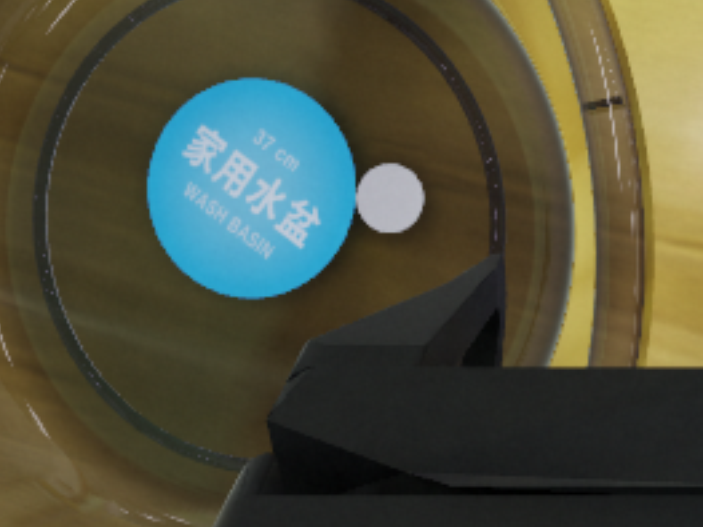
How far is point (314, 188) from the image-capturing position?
0.379 metres

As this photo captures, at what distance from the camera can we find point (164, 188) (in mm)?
410

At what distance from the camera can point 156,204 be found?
1.353 feet

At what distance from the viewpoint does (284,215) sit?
0.386 meters

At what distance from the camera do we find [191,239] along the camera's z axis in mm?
406

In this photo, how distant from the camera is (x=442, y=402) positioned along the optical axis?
113 mm

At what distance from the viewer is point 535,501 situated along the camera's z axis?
9.5 cm

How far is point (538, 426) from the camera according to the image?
0.351ft

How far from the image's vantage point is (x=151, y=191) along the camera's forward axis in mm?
413
